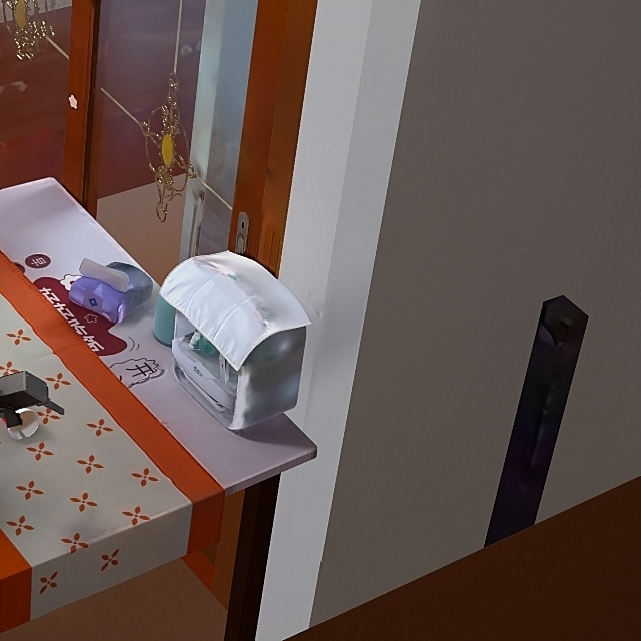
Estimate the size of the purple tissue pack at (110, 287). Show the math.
Actual size: about 16.6 cm
Endpoints: (80, 272), (143, 304)
Apparent size = sqrt((143 - 80)^2 + (304 - 272)^2) = 71 px
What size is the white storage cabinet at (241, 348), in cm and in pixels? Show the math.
Actual size: about 39.2 cm
Endpoints: (225, 251), (255, 423)
Apparent size = sqrt((255 - 225)^2 + (423 - 251)^2) = 175 px
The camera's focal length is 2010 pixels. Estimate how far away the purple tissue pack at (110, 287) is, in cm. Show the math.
Depth = focal length * actual size / apparent size = 2010 * 16.6 / 71 = 469.9 cm
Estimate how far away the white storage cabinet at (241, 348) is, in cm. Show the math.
Depth = focal length * actual size / apparent size = 2010 * 39.2 / 175 = 450.2 cm
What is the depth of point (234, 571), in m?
4.728
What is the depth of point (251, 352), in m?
4.306
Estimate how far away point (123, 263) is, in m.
4.777
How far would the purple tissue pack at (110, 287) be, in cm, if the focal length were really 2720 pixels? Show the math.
Depth = focal length * actual size / apparent size = 2720 * 16.6 / 71 = 635.9 cm
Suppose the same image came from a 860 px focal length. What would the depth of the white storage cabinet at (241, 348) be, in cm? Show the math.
Depth = focal length * actual size / apparent size = 860 * 39.2 / 175 = 192.6 cm
